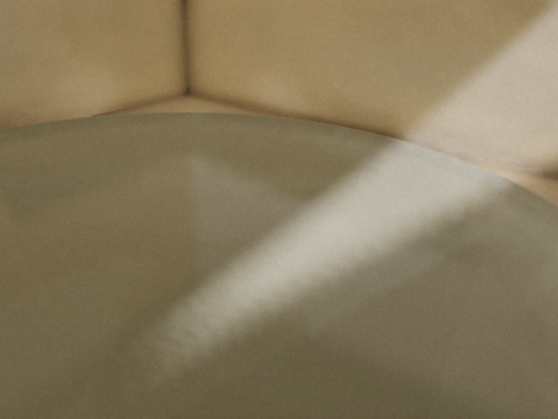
Prompt: Tell me how far into the scene the point at (144, 173) sits, measured from the camera. (in millimetres)
Response: 205mm

Prompt: Is the point at (99, 234) less than 300mm out from the lens? Yes or no?
Response: Yes

Prompt: In this photo, does the point at (441, 356) lie less than 260mm from the point the shot was taken from? Yes or no?
Response: Yes

Prompt: Tell me the distance between the camera and the point at (36, 266). (in millimetres)
Response: 136mm

